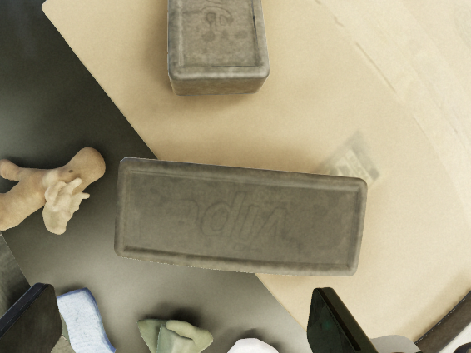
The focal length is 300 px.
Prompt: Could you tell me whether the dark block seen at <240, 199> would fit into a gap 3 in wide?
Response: yes

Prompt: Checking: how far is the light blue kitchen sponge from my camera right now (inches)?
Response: 15.7 in

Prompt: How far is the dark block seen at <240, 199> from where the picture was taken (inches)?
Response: 5.6 in

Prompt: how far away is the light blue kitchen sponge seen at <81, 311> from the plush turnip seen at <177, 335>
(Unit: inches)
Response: 6.0 in

